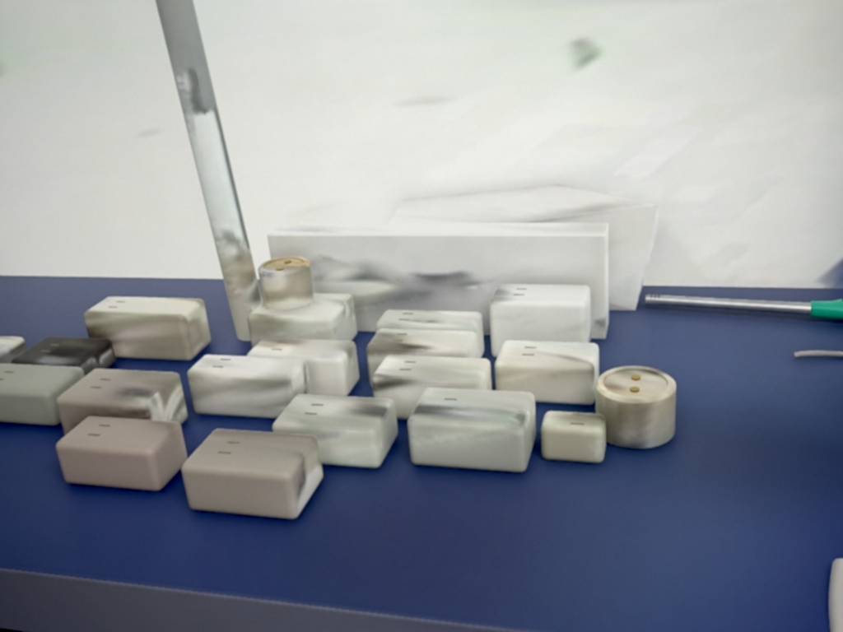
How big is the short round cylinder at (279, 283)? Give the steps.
Real size ≈ 3.6 cm
Endpoints: (260, 287), (312, 279)
Apparent size = √((312 − 260)² + (287 − 279)²) = 53 px
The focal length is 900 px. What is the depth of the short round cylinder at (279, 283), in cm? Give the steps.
Distance = focal length × real size / apparent size = 900 × 3.6 / 53 = 61.1 cm
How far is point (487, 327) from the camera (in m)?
0.626
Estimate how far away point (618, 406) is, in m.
0.470
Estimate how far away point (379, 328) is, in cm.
58.7
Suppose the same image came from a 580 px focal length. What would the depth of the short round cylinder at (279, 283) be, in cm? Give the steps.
Distance = focal length × real size / apparent size = 580 × 3.6 / 53 = 39.4 cm
